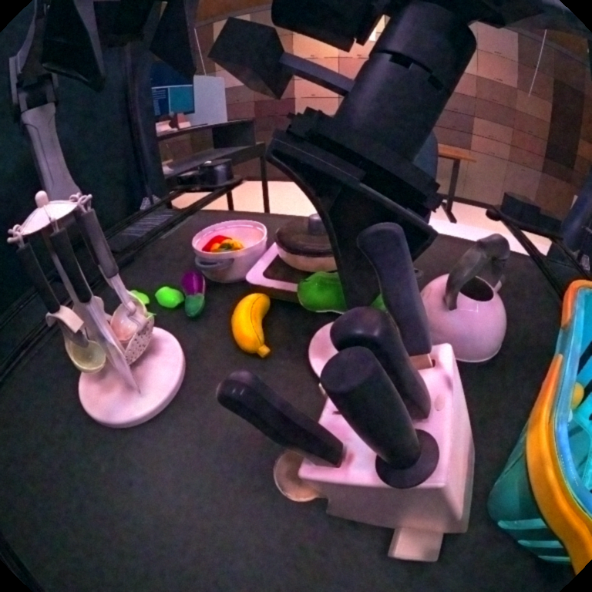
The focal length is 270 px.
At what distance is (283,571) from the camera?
12.2 centimetres

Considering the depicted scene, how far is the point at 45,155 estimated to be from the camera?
0.261 m

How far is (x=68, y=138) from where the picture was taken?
0.406m

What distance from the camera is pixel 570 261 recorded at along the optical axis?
1.460 feet

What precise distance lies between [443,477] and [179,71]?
0.957ft

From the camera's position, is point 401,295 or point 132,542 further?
point 132,542

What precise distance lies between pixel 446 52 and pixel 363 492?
220mm

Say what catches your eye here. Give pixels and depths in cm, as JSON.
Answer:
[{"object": "toy sharpening steel", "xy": [347, 389], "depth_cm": 5.6}, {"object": "toy turner", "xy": [61, 252], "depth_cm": 13.7}, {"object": "toy kitchen utensil", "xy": [26, 253], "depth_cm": 12.3}, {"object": "toy kettle", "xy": [469, 318], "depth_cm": 23.9}]

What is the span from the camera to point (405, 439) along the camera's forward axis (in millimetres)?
66

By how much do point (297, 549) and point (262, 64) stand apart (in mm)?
300

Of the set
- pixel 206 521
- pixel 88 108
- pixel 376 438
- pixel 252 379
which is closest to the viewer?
pixel 376 438

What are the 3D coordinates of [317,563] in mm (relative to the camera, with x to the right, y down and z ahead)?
(15, 189, 127)

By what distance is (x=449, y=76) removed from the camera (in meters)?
0.100

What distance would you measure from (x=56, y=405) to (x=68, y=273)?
0.201 meters

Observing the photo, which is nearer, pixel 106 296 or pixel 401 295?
pixel 401 295

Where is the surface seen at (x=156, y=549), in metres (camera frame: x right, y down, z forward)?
(-0.107, 0.195, 0.124)

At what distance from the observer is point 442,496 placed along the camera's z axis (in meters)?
0.072

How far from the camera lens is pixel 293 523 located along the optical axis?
153mm
